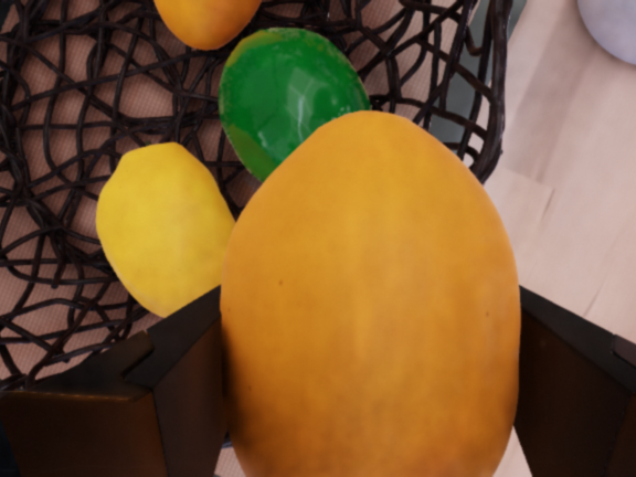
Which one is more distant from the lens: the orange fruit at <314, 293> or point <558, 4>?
Point <558, 4>
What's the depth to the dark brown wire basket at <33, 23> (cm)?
Around 27.2 cm
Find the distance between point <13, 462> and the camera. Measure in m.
Around 0.038 m
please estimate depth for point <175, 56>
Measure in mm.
Around 259 mm
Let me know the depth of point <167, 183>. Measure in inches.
Around 8.1 in
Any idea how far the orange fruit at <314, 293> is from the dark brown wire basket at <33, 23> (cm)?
Around 29.7 cm
